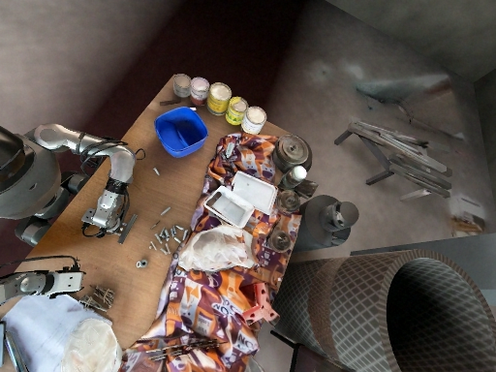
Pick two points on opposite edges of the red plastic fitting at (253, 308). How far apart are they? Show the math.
Actual size ~ 11.4 cm
Edges: (242, 313), (270, 302)
Size in pixels = sqrt((270 - 242)**2 + (313 - 302)**2) = 30 px
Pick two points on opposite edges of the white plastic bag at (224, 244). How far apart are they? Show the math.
Actual size ~ 28.0 cm
Edges: (184, 246), (250, 243)
Size in pixels = sqrt((250 - 184)**2 + (246 - 243)**2) = 66 px
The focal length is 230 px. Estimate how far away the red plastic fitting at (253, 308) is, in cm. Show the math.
Distance = focal length * actual size / size in pixels = 230 * 11.4 / 30 = 87.4 cm
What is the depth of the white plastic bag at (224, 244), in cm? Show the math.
Distance = focal length * actual size / size in pixels = 230 * 28.0 / 66 = 97.6 cm
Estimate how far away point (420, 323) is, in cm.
103.2
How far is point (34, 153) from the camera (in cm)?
60.0
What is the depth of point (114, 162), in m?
0.69
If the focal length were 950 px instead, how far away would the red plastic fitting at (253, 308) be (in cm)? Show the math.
Distance = focal length * actual size / size in pixels = 950 * 11.4 / 30 = 361.0 cm
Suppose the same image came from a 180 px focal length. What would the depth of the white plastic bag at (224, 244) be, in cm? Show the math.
Distance = focal length * actual size / size in pixels = 180 * 28.0 / 66 = 76.4 cm
